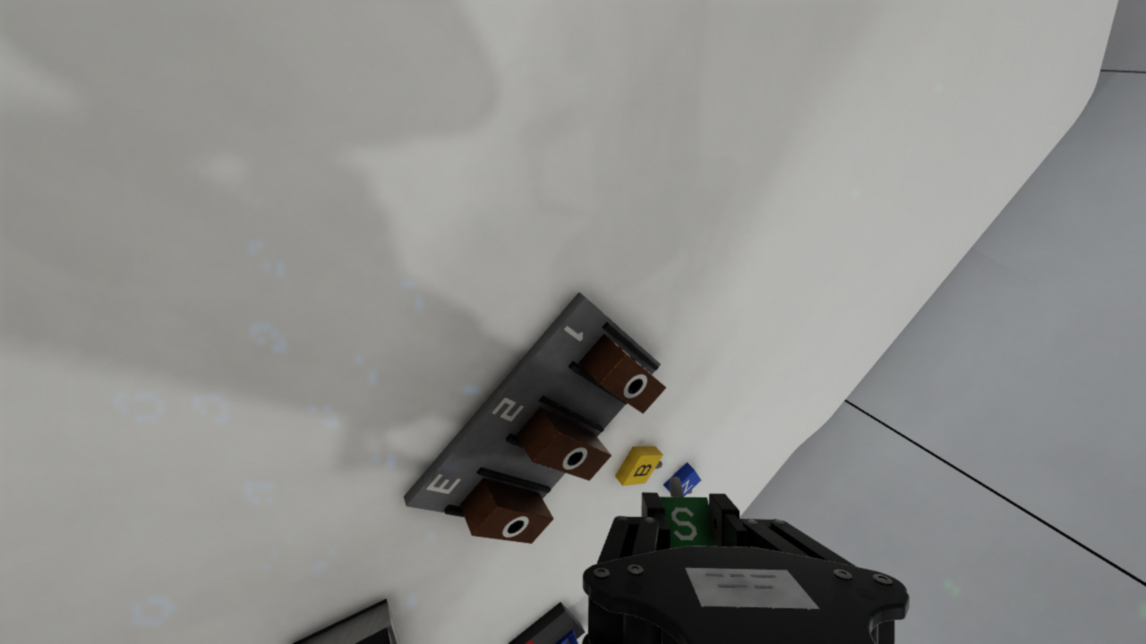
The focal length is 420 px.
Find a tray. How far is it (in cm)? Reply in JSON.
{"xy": [519, 394], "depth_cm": 18.9}
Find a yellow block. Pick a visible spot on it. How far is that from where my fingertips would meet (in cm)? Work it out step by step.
Where the fingertips would meet: at (682, 512), depth ≈ 18.7 cm
Yellow block: at (633, 475), depth ≈ 27.5 cm
Forward = object depth - fingertip depth = 27.5 - 18.7 = 8.8 cm
Right of the fingertips ≈ -0.9 cm
Down from the fingertips ≈ 1.5 cm
Straight-line distance = sqrt(forward^2 + right^2 + down^2) = sqrt(8.8^2 + (-0.9)^2 + 1.5^2) = 9.0 cm
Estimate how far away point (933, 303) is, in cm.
44.2
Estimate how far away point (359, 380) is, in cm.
15.3
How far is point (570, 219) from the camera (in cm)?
16.6
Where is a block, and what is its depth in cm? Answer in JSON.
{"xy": [617, 362], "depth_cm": 18.5}
